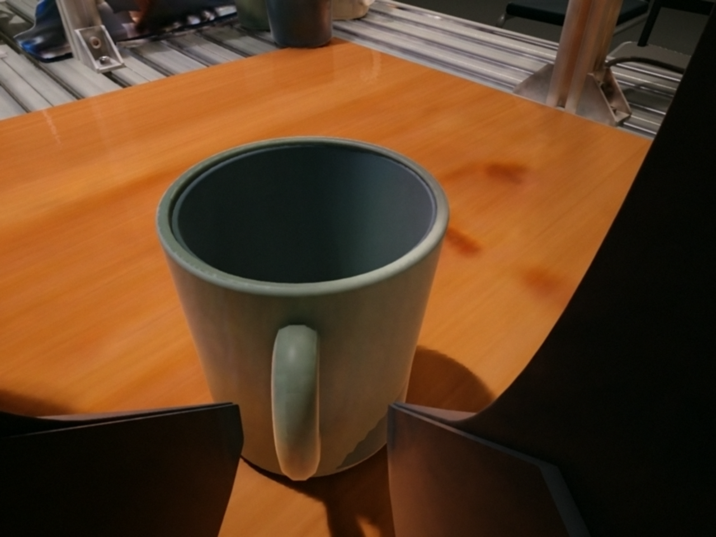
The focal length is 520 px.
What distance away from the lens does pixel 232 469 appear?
108 mm

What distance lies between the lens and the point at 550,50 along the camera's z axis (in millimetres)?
571

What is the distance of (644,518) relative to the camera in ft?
0.065

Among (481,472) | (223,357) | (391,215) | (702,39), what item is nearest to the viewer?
(702,39)

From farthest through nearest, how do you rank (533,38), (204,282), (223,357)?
(533,38) → (223,357) → (204,282)

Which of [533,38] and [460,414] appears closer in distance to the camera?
[460,414]

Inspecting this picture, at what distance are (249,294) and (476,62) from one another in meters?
0.497

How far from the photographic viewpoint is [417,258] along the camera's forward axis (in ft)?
0.413

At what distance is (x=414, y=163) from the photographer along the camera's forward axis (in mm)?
162

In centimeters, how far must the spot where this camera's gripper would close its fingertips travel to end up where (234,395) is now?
4.8

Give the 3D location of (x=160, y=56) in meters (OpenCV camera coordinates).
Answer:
(-0.211, -0.226, 0.553)

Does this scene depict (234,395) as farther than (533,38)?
No

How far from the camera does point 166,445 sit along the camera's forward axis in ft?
0.241

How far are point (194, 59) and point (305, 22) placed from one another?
0.430 ft

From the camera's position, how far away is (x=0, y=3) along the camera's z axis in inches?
29.33

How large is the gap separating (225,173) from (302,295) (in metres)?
0.069

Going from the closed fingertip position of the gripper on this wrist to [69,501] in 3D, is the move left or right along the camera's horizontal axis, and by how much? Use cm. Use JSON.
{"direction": "left", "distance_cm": 1.9}

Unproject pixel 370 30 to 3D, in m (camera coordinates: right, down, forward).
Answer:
(0.015, -0.289, 0.629)

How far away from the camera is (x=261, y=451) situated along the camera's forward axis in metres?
0.174

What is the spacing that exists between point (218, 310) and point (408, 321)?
5.1cm

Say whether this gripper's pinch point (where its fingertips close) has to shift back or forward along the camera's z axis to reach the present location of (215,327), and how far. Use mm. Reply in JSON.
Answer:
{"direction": "forward", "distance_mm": 18}

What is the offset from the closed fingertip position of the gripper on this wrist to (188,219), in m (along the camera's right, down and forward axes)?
(-0.040, -0.048, 0.037)

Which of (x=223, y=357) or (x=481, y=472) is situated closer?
(x=481, y=472)

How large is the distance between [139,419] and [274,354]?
0.173ft

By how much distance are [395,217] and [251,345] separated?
71mm

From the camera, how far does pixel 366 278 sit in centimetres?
11.9

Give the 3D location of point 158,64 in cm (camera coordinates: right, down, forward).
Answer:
(-20.7, -21.1, 53.5)
